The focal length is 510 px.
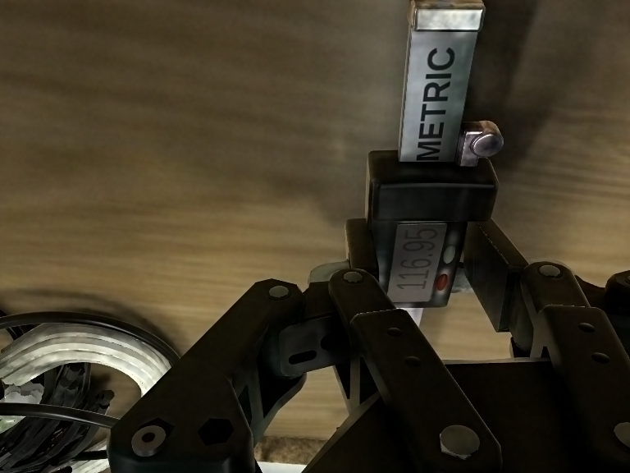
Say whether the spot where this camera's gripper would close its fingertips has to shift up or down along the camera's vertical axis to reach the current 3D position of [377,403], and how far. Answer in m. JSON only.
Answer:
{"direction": "down", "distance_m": 0.028}

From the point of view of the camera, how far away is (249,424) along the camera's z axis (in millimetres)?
108

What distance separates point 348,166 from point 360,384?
0.279ft

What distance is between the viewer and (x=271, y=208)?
182 millimetres

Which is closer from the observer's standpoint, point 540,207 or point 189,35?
point 189,35

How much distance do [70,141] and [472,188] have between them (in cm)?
12.5

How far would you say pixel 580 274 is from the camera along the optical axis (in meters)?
0.208

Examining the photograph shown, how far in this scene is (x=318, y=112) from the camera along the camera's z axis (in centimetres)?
15.6

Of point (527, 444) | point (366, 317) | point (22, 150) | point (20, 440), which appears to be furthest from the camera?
point (20, 440)

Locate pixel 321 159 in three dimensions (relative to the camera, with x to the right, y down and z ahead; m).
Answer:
(0.002, -0.025, 0.168)

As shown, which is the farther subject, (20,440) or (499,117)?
(20,440)

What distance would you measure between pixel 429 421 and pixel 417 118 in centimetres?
8.4

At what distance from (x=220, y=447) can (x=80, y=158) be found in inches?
4.83

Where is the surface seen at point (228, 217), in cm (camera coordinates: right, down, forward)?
(-3.2, -0.7, 18.5)

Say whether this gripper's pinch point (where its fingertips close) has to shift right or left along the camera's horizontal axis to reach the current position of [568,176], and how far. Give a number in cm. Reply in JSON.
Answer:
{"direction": "right", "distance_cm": 5.2}

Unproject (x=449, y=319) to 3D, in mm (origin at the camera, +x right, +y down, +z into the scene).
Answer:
(60, 37, 227)

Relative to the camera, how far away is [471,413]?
3.08 inches

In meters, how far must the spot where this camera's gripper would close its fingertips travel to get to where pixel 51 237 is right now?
0.135

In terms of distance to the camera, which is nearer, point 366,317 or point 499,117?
point 366,317

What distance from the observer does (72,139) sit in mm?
162

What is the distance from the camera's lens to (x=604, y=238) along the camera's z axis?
0.194 m

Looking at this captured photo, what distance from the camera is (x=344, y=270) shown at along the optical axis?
0.129m

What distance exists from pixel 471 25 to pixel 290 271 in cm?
11.8

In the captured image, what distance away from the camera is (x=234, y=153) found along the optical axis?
0.166 metres

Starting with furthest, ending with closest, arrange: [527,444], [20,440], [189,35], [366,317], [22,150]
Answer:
1. [20,440]
2. [22,150]
3. [189,35]
4. [366,317]
5. [527,444]

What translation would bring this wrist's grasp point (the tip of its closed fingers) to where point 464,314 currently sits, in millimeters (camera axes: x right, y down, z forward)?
(32, 33, 53)
